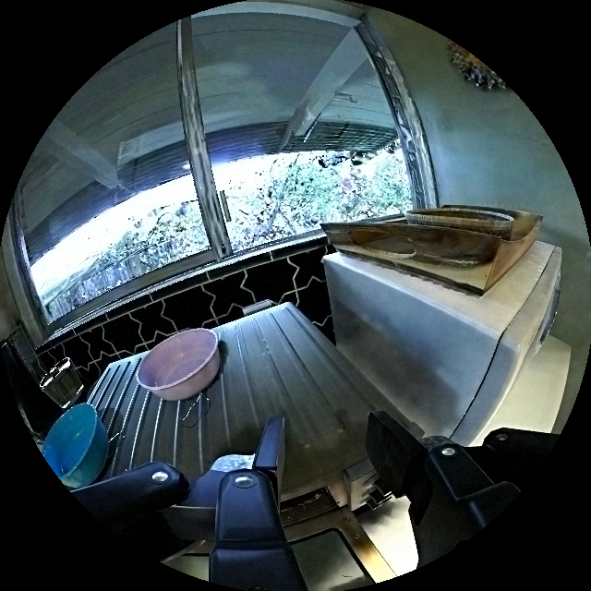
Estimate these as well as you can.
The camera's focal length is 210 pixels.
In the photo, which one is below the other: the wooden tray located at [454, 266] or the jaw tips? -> The jaw tips
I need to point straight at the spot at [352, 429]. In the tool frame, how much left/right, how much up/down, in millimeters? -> Right: 29 millimetres, then down: 36 millimetres
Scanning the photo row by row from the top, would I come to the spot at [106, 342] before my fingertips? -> Yes
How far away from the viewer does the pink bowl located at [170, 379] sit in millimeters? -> 218 millimetres
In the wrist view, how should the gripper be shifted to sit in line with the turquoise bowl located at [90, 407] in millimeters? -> Left: 250 millimetres, then down: 62 millimetres
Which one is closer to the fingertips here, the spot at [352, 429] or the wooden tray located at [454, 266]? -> The spot at [352, 429]
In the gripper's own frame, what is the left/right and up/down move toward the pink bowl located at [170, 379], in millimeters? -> Left: 177 millimetres, then down: 32 millimetres
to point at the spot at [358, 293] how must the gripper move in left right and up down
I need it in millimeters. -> Right: 89 millimetres, then up: 94 millimetres
